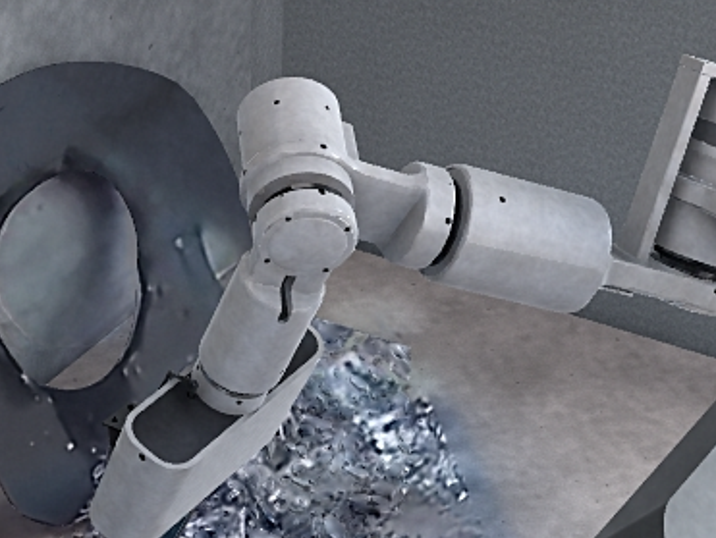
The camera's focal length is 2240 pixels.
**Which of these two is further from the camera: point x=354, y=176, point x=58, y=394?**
point x=58, y=394

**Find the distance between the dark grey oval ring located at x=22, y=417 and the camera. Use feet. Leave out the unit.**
6.1

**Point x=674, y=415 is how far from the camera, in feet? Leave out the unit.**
6.7

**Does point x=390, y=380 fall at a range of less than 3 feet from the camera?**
No.

